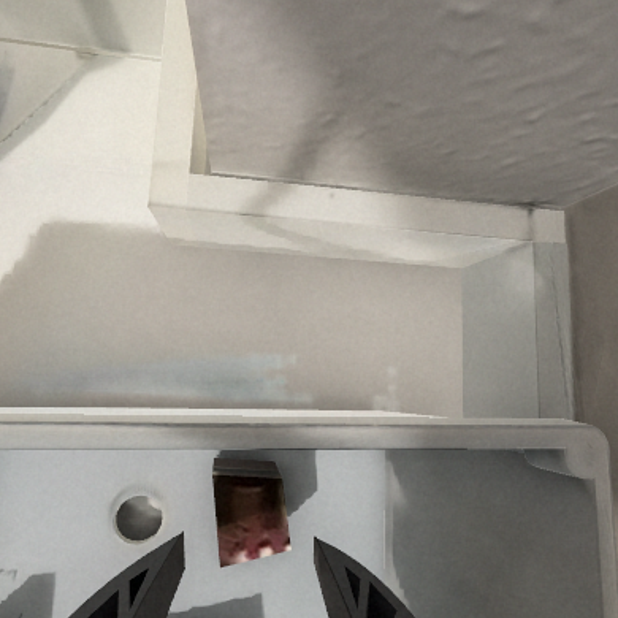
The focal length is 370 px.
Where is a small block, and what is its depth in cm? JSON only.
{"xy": [236, 490], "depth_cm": 15.3}
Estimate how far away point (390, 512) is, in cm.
18.1
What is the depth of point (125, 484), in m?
0.169
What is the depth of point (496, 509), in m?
0.121
